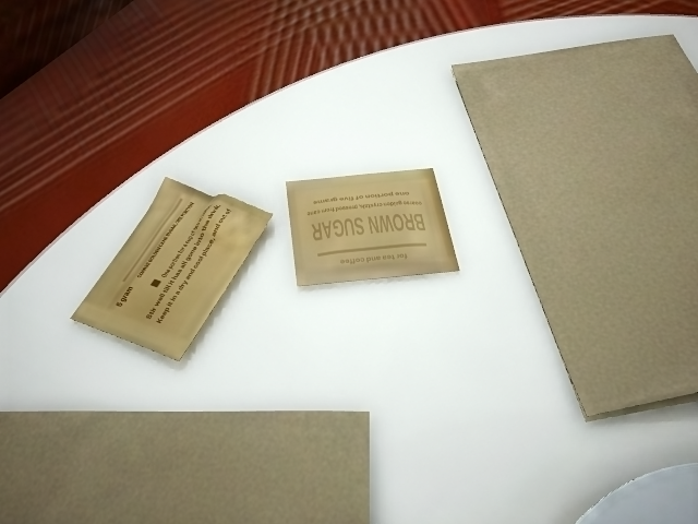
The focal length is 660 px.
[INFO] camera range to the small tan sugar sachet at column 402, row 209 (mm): 261
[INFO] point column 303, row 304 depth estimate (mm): 247
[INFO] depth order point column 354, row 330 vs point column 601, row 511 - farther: point column 354, row 330
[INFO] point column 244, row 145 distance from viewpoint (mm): 285
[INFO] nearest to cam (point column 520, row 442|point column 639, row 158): point column 520, row 442
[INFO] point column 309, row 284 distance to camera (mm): 248
